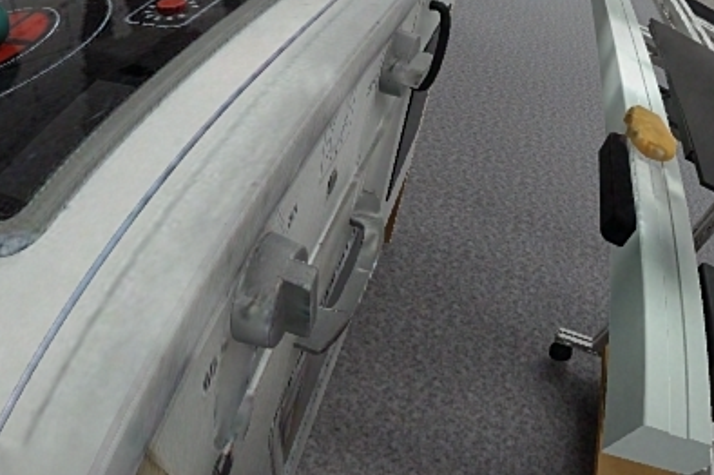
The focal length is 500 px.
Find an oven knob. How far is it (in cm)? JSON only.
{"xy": [267, 305], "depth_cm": 15.7}
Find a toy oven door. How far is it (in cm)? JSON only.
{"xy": [289, 387], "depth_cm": 28.8}
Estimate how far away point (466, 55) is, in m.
1.443
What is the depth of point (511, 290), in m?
0.953
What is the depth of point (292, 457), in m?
0.426
